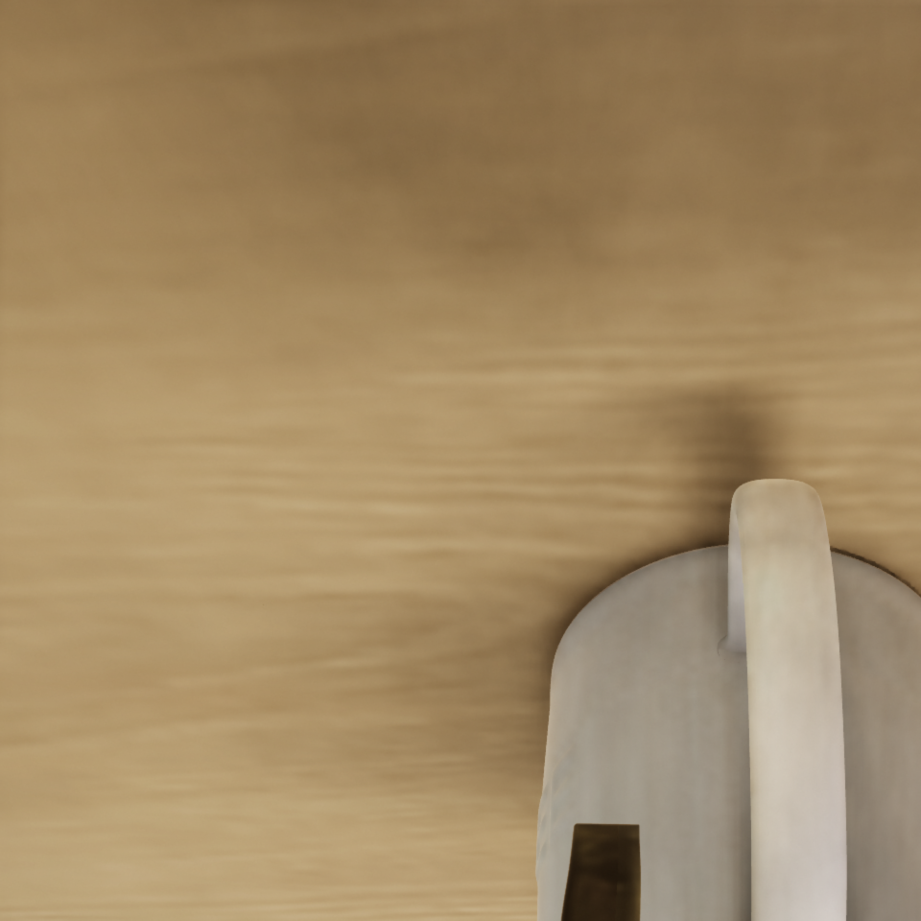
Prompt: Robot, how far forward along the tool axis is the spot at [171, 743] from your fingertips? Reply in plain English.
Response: Close to 165 mm.

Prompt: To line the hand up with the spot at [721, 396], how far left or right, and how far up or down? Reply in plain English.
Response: Move 9 mm to the left and 47 mm up to align with the spot at [721, 396].

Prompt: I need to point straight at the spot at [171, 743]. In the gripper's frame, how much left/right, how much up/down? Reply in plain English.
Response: The sideways and vertical offset from the gripper's axis to the spot at [171, 743] is 135 mm to the left and 42 mm down.

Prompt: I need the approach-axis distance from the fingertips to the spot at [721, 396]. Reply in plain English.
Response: Approx. 109 mm.

